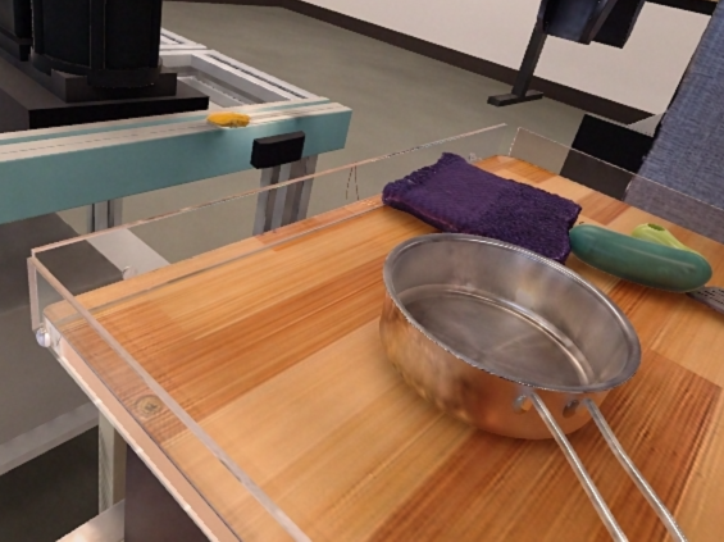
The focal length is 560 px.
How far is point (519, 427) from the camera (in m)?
0.188
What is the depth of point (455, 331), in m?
0.241
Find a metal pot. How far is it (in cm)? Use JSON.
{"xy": [556, 358], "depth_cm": 23.8}
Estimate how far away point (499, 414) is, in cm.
18.6
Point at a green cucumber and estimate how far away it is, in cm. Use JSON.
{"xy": [642, 264], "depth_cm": 30.0}
